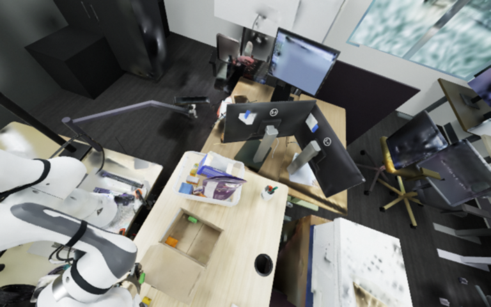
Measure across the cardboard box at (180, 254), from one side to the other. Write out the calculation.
Physical size ≈ 22.8 cm
Edges: (157, 244), (207, 267)
Apparent size = sqrt((207 - 157)^2 + (267 - 244)^2) = 55 px
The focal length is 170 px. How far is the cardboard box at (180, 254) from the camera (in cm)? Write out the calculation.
Distance = focal length * physical size / apparent size = 170 * 22.8 / 55 = 70.5 cm
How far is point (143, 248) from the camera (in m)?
0.78
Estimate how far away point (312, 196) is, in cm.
116.5
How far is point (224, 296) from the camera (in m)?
0.74
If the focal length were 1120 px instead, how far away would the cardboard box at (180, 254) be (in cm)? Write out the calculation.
Distance = focal length * physical size / apparent size = 1120 * 22.8 / 55 = 464.3 cm
